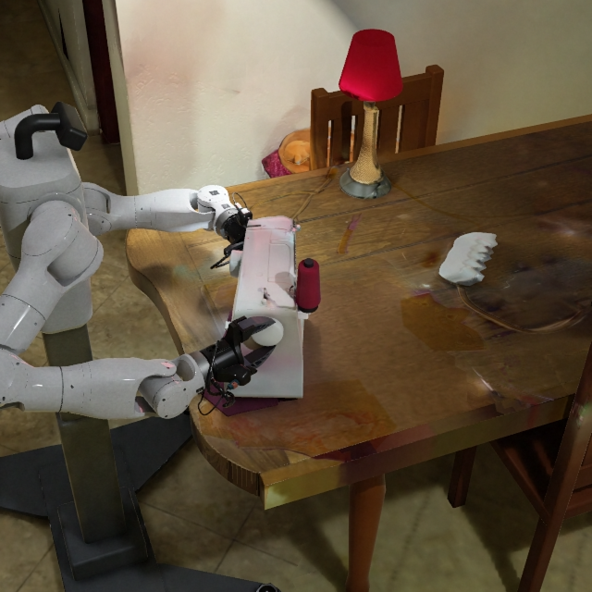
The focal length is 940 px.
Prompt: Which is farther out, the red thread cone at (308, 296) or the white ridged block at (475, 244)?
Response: the white ridged block

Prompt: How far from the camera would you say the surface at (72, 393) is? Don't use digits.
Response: one hundred sixty-nine centimetres

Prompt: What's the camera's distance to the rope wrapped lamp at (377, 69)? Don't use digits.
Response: two hundred forty-three centimetres

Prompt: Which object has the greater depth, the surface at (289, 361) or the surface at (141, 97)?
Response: the surface at (141, 97)

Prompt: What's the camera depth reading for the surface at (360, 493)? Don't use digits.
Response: two hundred twenty-eight centimetres

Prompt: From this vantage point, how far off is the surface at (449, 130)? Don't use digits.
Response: three hundred sixty-five centimetres

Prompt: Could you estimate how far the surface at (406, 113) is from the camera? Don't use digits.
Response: two hundred eighty-six centimetres

